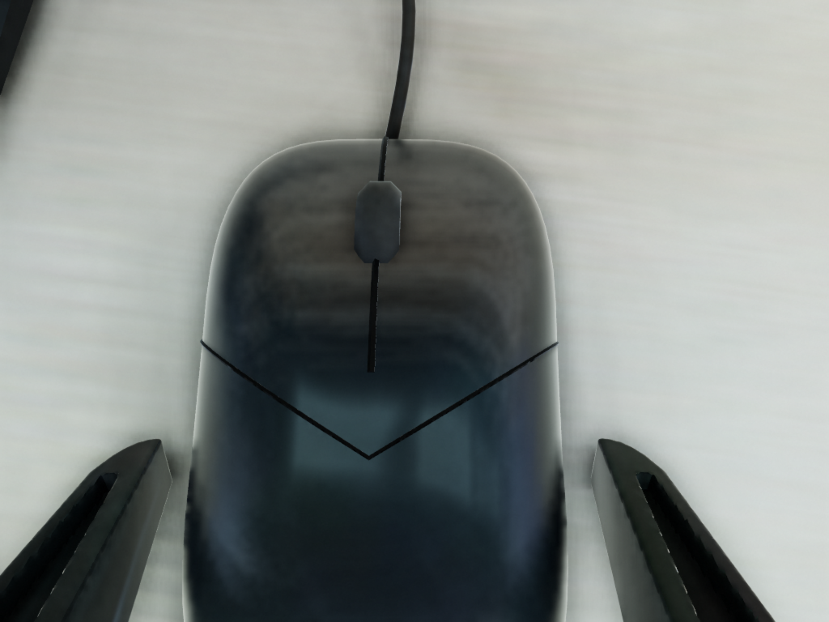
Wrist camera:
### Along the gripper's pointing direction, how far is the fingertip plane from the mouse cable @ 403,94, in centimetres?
About 4.4 centimetres along the axis.

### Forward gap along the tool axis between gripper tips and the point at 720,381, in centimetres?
Something like 1.5 centimetres.

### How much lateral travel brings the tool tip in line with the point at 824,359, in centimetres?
Should be 7.3 centimetres right.

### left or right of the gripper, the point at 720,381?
Right, as far as I can tell.

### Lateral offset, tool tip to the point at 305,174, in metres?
Approximately 0.011 metres left.

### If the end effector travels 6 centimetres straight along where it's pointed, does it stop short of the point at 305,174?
No.

